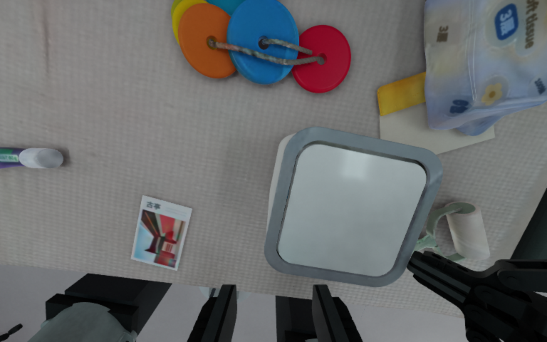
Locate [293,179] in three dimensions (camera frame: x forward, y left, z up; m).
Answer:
(0.144, -0.017, -0.008)

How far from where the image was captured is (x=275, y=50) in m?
0.244

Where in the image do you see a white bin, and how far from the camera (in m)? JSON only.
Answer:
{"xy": [332, 233], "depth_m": 0.153}

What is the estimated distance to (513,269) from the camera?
0.114m

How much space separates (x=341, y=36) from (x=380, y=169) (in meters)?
0.233

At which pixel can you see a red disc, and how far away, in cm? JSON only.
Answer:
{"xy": [323, 75], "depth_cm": 26.6}

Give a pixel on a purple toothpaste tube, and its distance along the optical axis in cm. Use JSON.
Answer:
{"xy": [9, 159], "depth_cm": 26.8}

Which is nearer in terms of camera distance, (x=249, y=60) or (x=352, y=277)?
(x=352, y=277)

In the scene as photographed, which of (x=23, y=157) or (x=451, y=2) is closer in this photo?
(x=451, y=2)

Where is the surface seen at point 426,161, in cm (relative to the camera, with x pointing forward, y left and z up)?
(14.1, -12.9, 0.8)

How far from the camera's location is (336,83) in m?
0.269

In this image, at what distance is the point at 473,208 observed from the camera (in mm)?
295

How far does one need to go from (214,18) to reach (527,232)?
1.284 metres

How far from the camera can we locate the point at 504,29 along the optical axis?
197 mm

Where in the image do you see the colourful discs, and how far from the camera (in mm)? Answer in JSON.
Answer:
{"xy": [262, 55], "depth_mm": 234}

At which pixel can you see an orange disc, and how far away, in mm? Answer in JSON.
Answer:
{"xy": [196, 25], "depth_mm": 227}

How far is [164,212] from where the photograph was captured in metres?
0.319

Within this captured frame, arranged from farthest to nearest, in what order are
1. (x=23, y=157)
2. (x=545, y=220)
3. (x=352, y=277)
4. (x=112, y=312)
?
(x=545, y=220), (x=112, y=312), (x=23, y=157), (x=352, y=277)

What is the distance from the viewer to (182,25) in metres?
0.222

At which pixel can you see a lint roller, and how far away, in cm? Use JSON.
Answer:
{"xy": [471, 247], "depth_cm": 30.7}

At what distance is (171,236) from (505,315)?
0.428 metres

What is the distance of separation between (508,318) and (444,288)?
39 millimetres

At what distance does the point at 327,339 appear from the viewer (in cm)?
6.9
